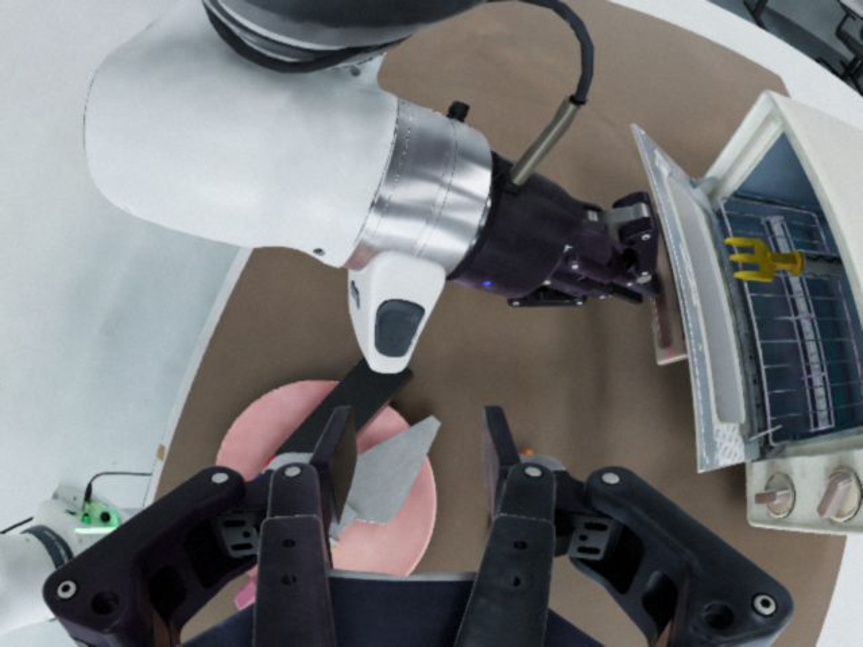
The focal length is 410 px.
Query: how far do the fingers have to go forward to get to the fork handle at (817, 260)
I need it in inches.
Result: Roughly 6.3 inches
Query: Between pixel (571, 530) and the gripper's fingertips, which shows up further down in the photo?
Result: Pixel (571, 530)
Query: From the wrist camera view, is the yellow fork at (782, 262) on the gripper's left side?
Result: No
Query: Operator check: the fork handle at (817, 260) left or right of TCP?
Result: Right
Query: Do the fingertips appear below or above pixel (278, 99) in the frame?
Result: Below
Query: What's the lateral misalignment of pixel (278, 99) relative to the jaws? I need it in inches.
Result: 2.0 inches to the left
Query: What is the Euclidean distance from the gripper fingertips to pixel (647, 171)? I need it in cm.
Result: Roughly 27.9 centimetres
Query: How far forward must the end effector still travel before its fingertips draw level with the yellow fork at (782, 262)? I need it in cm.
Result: Roughly 17.1 centimetres
